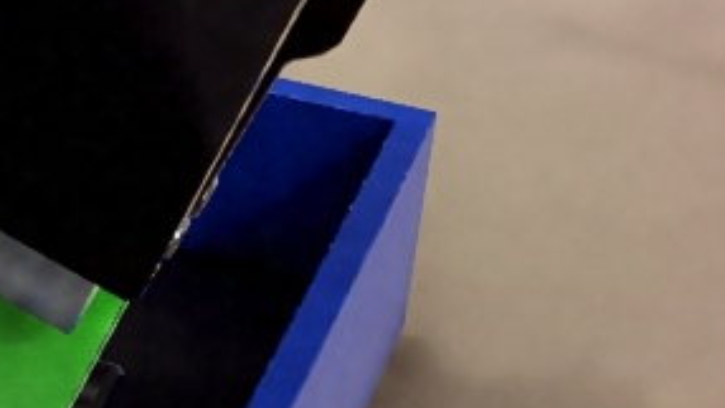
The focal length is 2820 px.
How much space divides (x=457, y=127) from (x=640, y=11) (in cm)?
6.3

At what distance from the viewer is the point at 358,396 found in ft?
1.241

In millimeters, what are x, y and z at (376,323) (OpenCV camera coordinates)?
(2, 16, 379)

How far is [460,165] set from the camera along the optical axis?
0.456 m

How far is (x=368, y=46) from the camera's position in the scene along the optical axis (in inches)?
19.27

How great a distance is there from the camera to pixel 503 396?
0.399m

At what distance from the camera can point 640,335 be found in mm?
417

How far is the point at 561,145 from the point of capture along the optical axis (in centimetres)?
46.6

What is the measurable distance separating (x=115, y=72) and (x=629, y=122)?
0.236 m

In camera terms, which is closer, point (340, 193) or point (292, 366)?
point (292, 366)

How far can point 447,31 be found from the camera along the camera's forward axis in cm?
49.8

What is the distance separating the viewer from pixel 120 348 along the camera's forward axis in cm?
38.2

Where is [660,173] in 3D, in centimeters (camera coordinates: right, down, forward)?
(4.9, -0.5, 46.2)

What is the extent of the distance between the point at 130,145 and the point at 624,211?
202 mm

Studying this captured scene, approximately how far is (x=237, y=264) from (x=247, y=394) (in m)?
0.033

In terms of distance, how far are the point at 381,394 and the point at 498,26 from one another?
0.124 meters

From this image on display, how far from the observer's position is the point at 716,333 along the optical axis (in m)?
0.421

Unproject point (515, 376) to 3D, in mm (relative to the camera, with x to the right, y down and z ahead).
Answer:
(22, 25, 404)

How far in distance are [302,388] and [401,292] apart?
71mm
